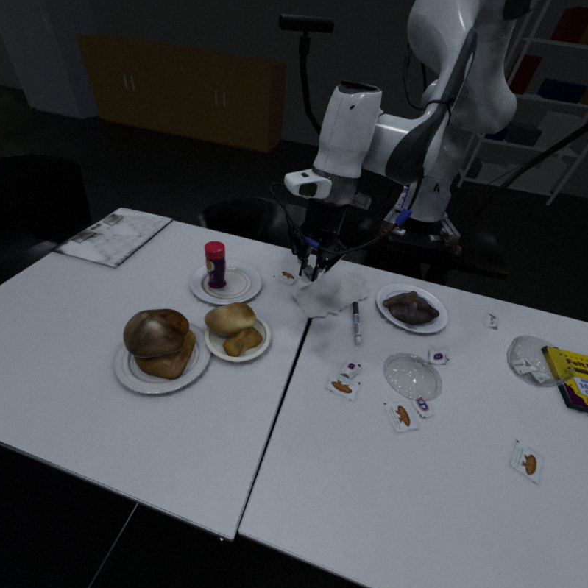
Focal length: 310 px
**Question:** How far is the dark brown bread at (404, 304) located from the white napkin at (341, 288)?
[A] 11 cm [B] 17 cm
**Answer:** B

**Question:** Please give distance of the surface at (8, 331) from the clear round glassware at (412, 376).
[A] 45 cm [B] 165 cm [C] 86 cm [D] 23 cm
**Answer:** C

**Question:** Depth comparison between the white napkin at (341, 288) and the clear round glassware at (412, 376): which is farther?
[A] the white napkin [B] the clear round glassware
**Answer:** A

